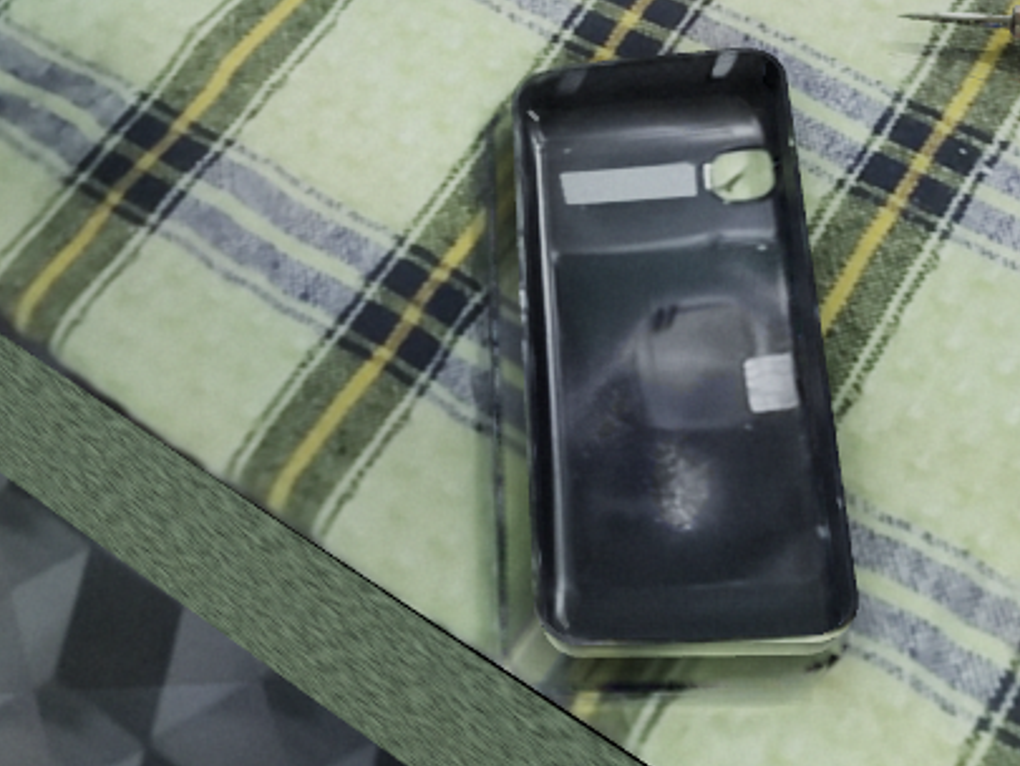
How wide is the black phone back cover seen at (678,359) where the fingers would close on it? Measure in cm. Number only.
5.5
In this picture, how far from the camera is the black phone back cover seen at (678,359)? Measure in cm. Number only.
34.9
